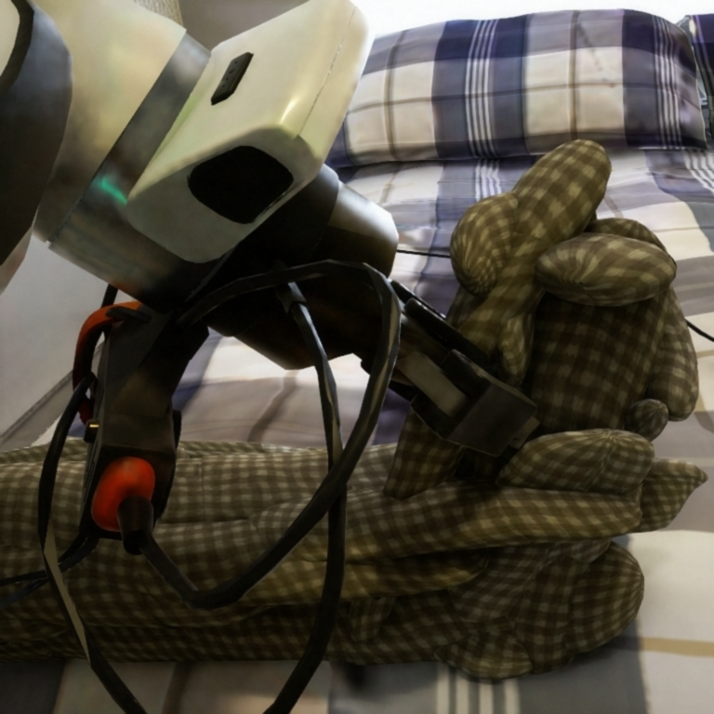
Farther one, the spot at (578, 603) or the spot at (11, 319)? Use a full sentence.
Seen from the camera, of the spot at (578, 603) and the spot at (11, 319) the further one is the spot at (11, 319).

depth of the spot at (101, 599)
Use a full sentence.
The distance between the lens and the spot at (101, 599) is 0.356 meters.

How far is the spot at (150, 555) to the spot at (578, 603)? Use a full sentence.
The distance separating the spot at (150, 555) and the spot at (578, 603) is roughly 0.210 meters.

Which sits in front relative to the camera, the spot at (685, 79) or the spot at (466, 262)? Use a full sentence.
Between the spot at (685, 79) and the spot at (466, 262), the one more in the foreground is the spot at (466, 262).

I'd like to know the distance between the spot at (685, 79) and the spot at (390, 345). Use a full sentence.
Going straight from the spot at (685, 79) to the spot at (390, 345) covers 1.205 meters.

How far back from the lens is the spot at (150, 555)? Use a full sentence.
The z-distance from the camera to the spot at (150, 555) is 0.213 meters.

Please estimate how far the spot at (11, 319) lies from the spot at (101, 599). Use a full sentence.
Between the spot at (11, 319) and the spot at (101, 599), the distance is 1.173 meters.

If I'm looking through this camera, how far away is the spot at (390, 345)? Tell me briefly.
The spot at (390, 345) is at a depth of 0.191 meters.

